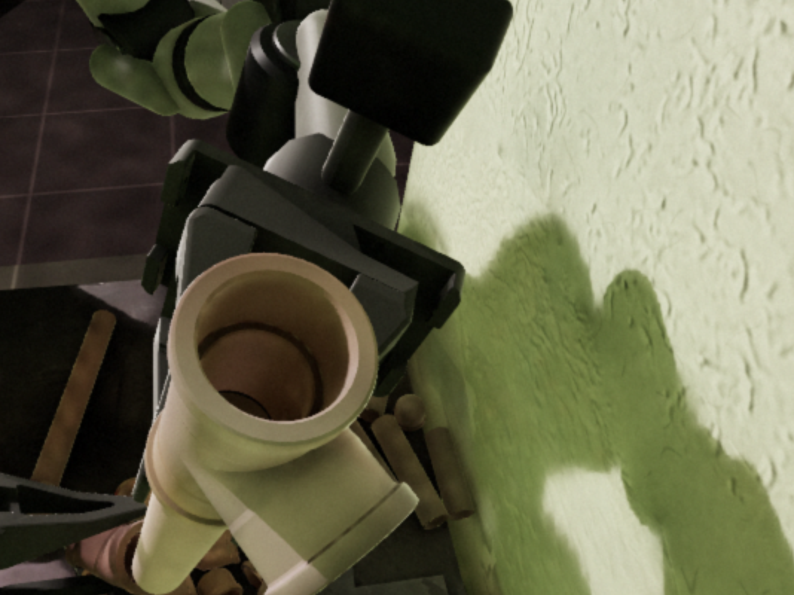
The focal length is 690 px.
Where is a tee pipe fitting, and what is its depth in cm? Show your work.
Position in the image: (301, 484)
Opposite edges: (173, 315), (390, 532)
Apparent size = sqrt((390 - 173)^2 + (532 - 315)^2) = 307 px
Actual size ≈ 5.3 cm
Distance = focal length * actual size / apparent size = 690 * 5.3 / 307 = 11.9 cm
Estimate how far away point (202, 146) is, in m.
0.22
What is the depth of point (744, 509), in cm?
31.1
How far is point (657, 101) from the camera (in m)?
0.34
